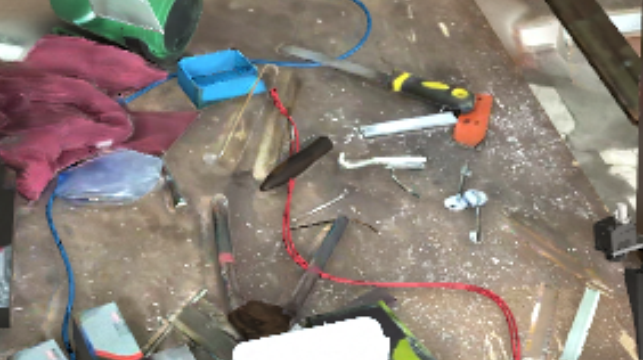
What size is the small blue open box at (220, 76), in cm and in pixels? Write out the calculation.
Real size ≈ 9.0 cm
Edges: (180, 86), (255, 68)
Apparent size = sqrt((255 - 180)^2 + (86 - 68)^2) = 77 px
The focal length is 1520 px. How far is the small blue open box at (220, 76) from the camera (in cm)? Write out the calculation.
Distance from the camera = focal length * real size / apparent size = 1520 * 9.0 / 77 = 177.7 cm
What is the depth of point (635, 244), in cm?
121.0
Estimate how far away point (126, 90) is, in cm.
172.2
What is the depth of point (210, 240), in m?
1.508
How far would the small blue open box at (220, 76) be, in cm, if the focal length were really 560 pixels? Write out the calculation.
Distance from the camera = focal length * real size / apparent size = 560 * 9.0 / 77 = 65.5 cm
